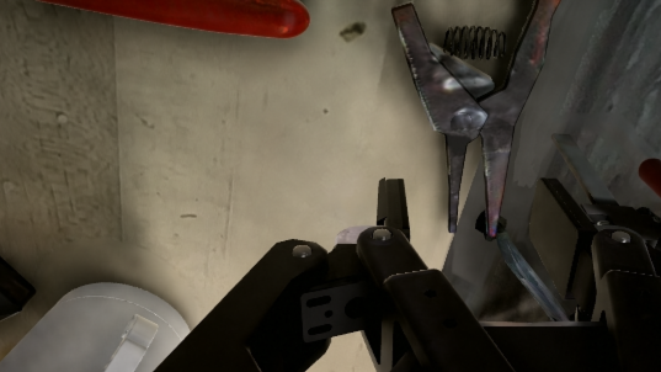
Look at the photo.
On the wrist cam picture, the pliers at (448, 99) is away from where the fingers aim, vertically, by 2.7 cm up.
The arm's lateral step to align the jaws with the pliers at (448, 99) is 0.4 cm left.
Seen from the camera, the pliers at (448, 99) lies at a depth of 18.2 cm.
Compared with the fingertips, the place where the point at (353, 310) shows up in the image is lower.
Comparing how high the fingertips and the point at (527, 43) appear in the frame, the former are lower.
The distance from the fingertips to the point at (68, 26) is 14.7 cm.
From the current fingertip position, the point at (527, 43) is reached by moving 2.1 cm right, 4.6 cm up and 2.5 cm forward.
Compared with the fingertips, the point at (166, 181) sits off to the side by 11.3 cm left.
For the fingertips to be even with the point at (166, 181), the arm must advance 4.0 cm.
